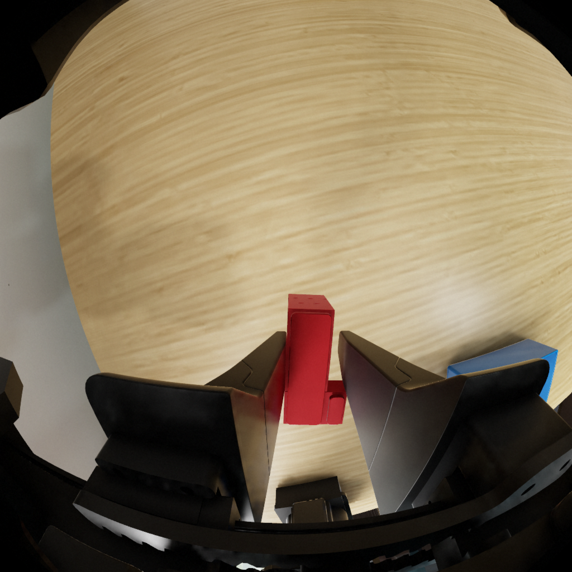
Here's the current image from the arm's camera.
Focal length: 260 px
Seen from the camera, the red toy brick at x=319, y=393 lies at a depth of 91 mm.
Seen from the camera, the spot at pixel x=276, y=382 lies at a depth of 74 mm.
Seen from the camera, the spot at pixel x=264, y=203 lies at a depth of 169 mm.
